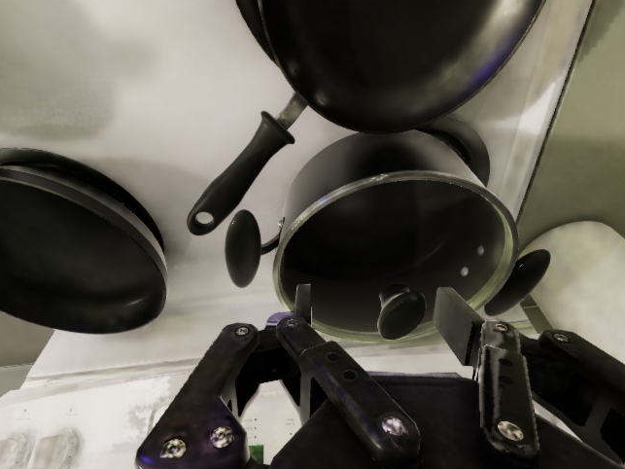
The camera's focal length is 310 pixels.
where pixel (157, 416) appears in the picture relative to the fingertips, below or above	below
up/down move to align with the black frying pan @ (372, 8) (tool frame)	18.3 cm up
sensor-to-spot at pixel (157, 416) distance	38.6 cm
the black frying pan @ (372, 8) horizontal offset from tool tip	1.3 cm right
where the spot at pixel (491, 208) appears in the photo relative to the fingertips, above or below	above
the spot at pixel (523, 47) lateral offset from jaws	15.6 cm right
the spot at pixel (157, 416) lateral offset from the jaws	22.7 cm left
